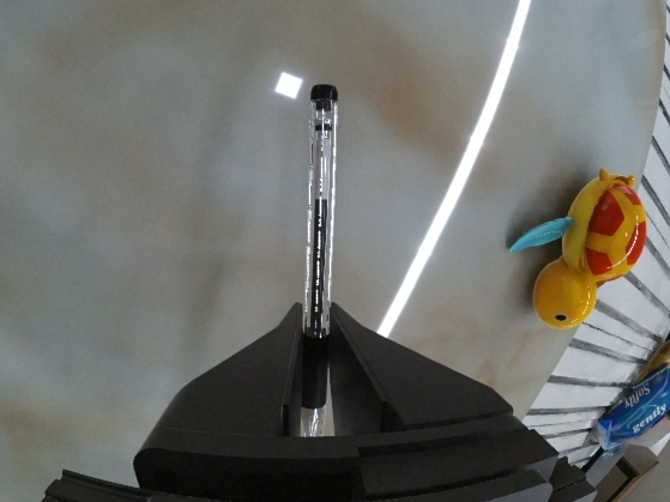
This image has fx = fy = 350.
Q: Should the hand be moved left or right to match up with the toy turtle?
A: right
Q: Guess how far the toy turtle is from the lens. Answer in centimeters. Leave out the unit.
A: 15.1
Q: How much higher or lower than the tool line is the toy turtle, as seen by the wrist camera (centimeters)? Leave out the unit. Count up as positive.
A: +2.9
